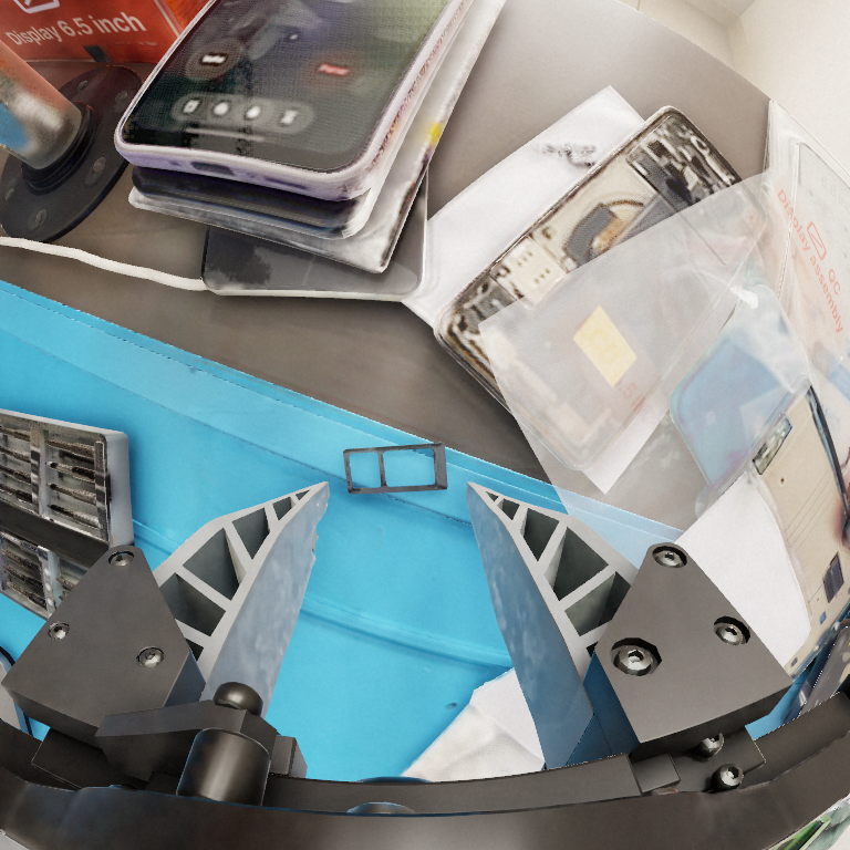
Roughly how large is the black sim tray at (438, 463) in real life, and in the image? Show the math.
Actual size ≈ 3.0 cm
Edge pixels: (345, 472), (445, 465)
Apparent size = √((445 - 345)² + (472 - 465)²) = 100 px
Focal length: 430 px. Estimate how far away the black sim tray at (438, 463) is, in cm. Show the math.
Depth = focal length · actual size / apparent size = 430 · 3.0 / 100 = 12.9 cm
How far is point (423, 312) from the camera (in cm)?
12.9
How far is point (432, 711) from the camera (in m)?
0.138
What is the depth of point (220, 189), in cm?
9.7
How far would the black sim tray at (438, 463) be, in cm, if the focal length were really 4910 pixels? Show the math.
Depth = focal length · actual size / apparent size = 4910 · 3.0 / 100 = 147.3 cm
